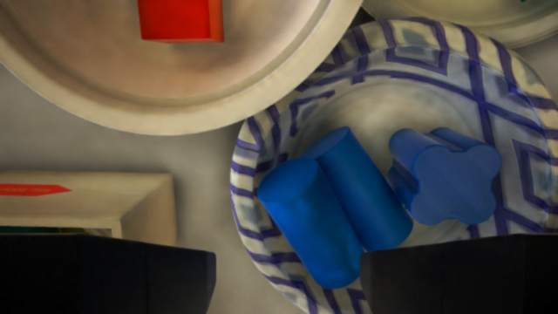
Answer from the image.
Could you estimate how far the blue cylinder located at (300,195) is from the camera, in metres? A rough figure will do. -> Around 0.14 m
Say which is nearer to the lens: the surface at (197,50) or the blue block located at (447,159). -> The blue block located at (447,159)
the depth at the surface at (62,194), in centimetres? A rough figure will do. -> Around 17 cm
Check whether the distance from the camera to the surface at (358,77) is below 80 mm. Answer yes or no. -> No
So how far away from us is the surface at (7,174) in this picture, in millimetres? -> Around 197 mm
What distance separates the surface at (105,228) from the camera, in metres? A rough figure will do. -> Around 0.15 m
